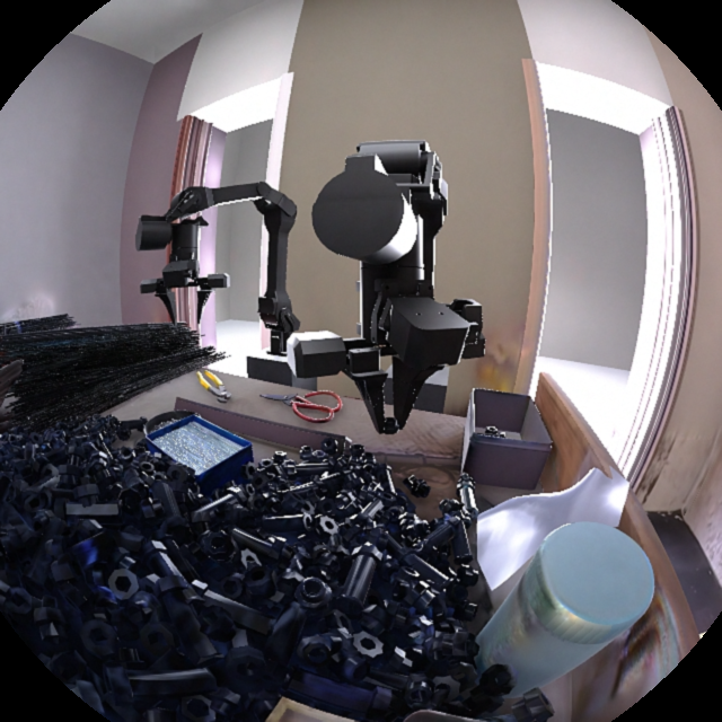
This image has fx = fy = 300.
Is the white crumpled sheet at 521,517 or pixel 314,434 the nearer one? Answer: The white crumpled sheet at 521,517
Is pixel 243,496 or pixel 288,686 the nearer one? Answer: Pixel 288,686
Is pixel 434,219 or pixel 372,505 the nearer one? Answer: Pixel 372,505
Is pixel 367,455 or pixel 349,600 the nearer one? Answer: Pixel 349,600
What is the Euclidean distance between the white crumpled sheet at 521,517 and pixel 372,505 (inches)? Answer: 4.8 inches
